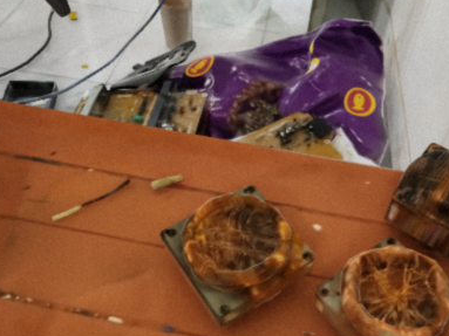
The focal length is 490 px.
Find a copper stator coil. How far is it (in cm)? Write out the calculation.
Pixel: (233, 238)
Edges: (206, 201), (271, 298)
Apparent size = sqrt((271 - 206)^2 + (298 - 201)^2) = 117 px
Real size ≈ 7.8 cm
Depth = focal length * real size / apparent size = 490 * 7.8 / 117 = 32.7 cm
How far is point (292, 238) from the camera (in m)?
0.328
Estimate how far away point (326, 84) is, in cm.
93.3
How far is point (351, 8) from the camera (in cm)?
120.1
